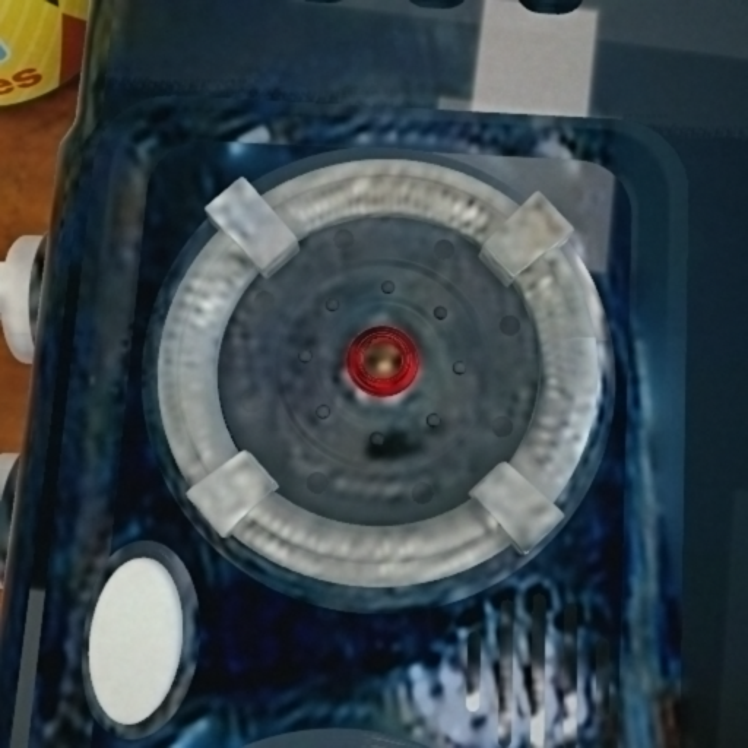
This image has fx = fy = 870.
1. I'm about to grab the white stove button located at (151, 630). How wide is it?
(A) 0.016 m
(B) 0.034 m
(A)
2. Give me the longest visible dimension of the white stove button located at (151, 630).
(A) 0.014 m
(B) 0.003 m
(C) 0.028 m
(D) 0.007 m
(C)
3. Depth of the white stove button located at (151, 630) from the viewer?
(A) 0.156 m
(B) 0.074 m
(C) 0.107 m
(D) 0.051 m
(A)
